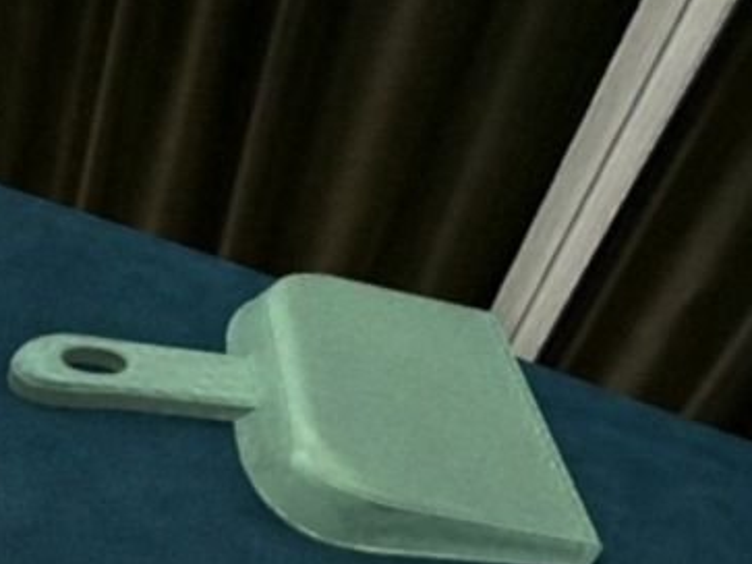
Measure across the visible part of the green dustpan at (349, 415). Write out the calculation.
Real size ~ 20.5 cm
Edges: (27, 342), (565, 464)
Size in pixels = sqrt((565 - 27)**2 + (464 - 342)**2) = 552 px
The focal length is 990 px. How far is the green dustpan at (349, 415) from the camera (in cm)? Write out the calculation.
Depth = focal length * real size / size in pixels = 990 * 20.5 / 552 = 36.8 cm
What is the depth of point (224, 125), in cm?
57.0
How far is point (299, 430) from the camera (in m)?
0.337
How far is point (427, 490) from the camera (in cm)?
33.8
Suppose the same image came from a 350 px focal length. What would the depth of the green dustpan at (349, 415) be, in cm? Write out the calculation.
Depth = focal length * real size / size in pixels = 350 * 20.5 / 552 = 13.0 cm
